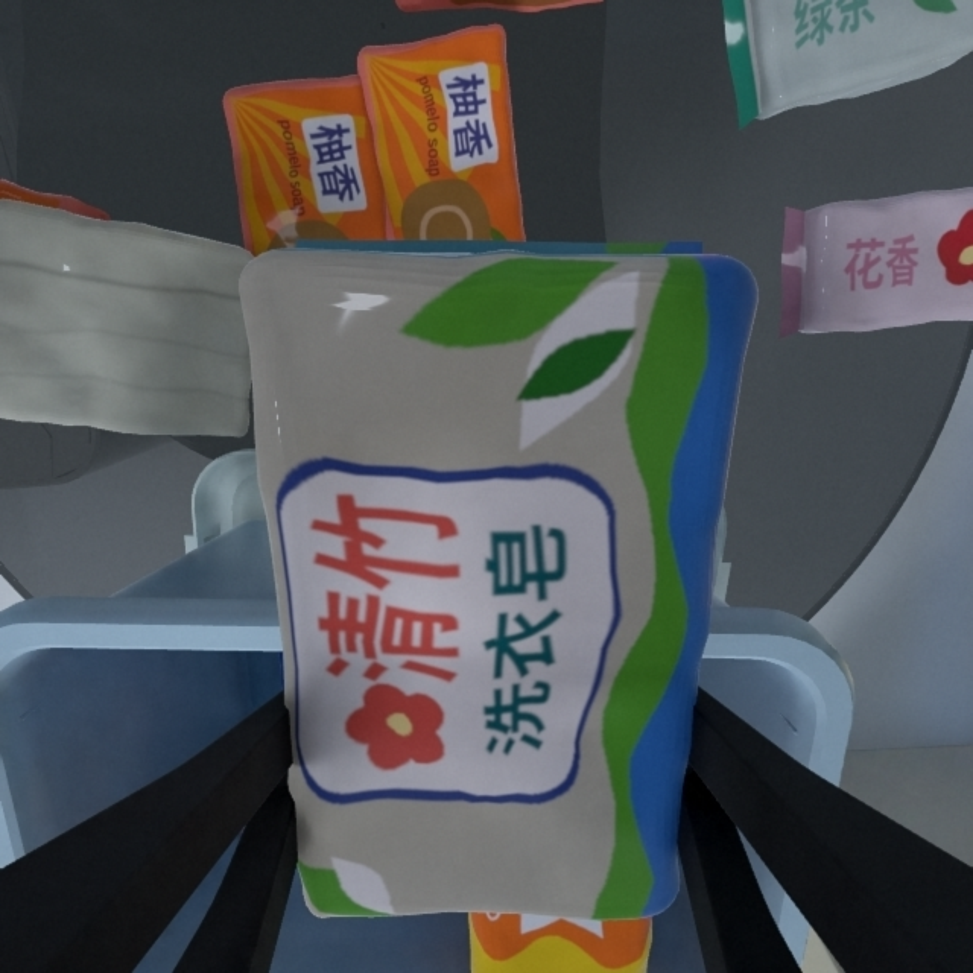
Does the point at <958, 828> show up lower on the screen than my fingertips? yes
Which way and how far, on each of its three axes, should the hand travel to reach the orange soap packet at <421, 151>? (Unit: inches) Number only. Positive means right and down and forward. [-1.3, -4.2, 8.8]
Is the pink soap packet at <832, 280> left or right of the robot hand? right
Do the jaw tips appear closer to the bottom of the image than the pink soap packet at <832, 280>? yes
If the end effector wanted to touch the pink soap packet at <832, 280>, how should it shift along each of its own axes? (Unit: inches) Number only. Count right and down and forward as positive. [6.4, -2.1, 8.9]
